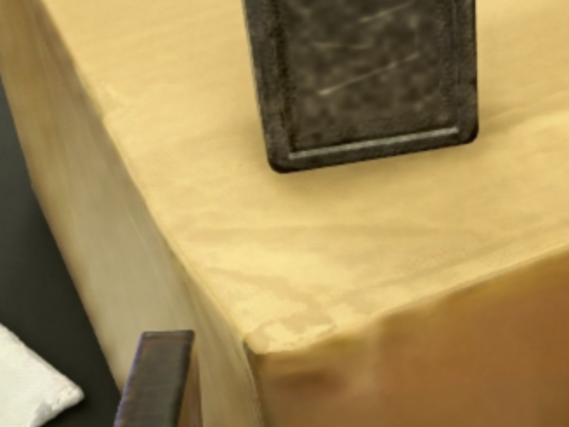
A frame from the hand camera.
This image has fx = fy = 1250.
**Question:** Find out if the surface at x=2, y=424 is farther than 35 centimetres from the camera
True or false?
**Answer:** true

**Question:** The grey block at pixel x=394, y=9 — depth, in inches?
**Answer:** 10.6

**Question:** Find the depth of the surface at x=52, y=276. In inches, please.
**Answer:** 27.2

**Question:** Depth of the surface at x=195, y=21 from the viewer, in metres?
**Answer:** 0.355

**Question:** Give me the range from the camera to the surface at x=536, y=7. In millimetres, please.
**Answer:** 339

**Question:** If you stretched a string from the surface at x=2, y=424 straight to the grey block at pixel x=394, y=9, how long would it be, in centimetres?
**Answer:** 39.3

